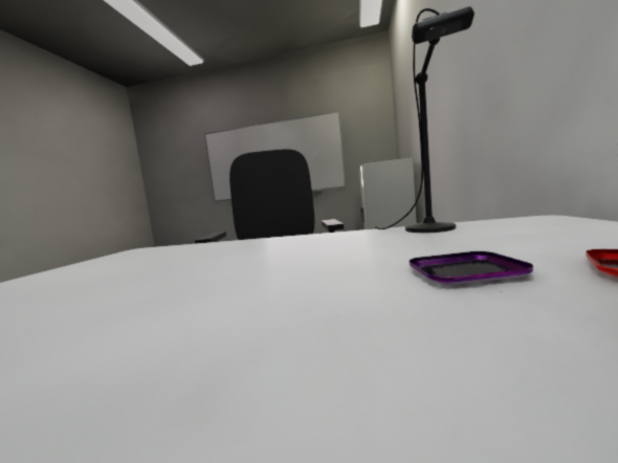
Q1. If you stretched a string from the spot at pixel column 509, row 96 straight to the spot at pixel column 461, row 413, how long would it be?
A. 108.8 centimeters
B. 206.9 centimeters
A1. A

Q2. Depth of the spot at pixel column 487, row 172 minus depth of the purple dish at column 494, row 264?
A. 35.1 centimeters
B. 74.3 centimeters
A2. B

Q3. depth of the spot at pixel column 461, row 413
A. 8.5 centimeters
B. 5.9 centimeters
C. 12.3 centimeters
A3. C

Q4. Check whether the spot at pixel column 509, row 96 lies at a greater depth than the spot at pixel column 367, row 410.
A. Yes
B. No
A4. A

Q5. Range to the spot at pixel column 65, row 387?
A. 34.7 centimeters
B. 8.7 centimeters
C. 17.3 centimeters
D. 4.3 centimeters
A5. C

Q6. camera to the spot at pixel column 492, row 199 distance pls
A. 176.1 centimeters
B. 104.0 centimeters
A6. B

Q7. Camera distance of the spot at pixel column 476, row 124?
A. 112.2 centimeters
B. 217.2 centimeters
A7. A

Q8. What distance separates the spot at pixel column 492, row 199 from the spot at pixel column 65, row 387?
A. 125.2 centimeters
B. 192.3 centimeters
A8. A

